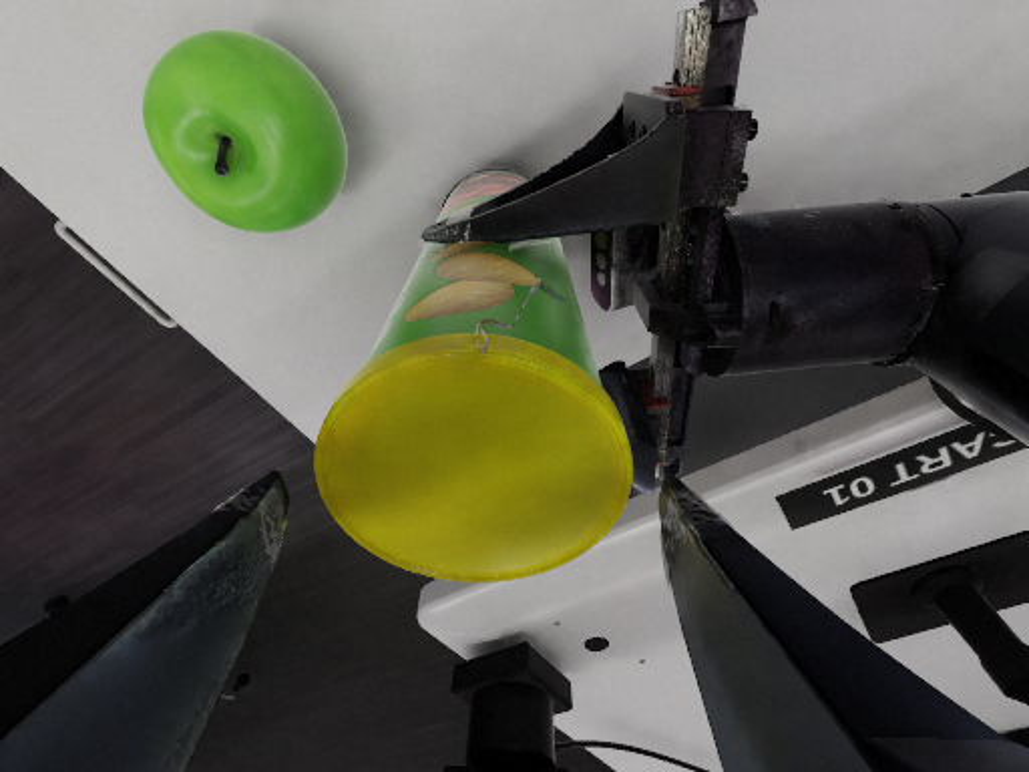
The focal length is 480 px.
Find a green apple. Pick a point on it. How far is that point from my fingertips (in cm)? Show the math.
Where the fingertips would meet: at (473, 491), depth: about 11.0 cm
Green apple: at (232, 131), depth: about 19.2 cm
Forward = object depth - fingertip depth = 19.2 - 11.0 = 8.2 cm
Right of the fingertips: about -10.5 cm
Down from the fingertips: about -12.7 cm
Total distance = sqrt(forward^2 + right^2 + down^2) = sqrt(8.2^2 + (-10.5)^2 + (-12.7)^2) = 18.4 cm
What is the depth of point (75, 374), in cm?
112.0
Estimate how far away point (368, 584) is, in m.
1.569
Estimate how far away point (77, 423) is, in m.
1.200
